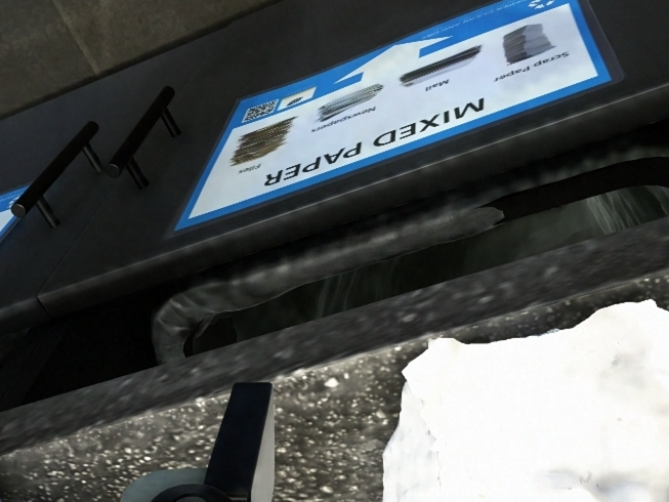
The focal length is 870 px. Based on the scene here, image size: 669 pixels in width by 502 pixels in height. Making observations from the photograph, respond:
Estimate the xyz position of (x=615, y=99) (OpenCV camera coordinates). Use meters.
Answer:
(0.146, -0.079, 0.452)

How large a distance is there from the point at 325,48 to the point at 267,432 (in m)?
0.669

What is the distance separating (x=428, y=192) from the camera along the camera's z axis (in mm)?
492

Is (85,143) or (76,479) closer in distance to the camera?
(76,479)

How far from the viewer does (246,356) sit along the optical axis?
36.6 centimetres

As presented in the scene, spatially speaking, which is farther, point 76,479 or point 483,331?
point 76,479

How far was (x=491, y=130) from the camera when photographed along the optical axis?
48.3 centimetres

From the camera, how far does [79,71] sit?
122.2 cm

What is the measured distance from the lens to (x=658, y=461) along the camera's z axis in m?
0.294

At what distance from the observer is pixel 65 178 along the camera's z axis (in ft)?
2.575

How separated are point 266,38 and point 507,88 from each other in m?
0.444

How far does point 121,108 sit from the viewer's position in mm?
932

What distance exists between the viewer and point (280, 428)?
1.170 ft

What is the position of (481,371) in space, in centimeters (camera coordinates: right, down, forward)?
(5.0, 4.1, 29.5)

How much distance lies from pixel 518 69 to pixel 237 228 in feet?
0.658

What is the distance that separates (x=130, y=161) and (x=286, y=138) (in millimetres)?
124

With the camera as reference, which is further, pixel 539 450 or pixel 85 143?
pixel 85 143
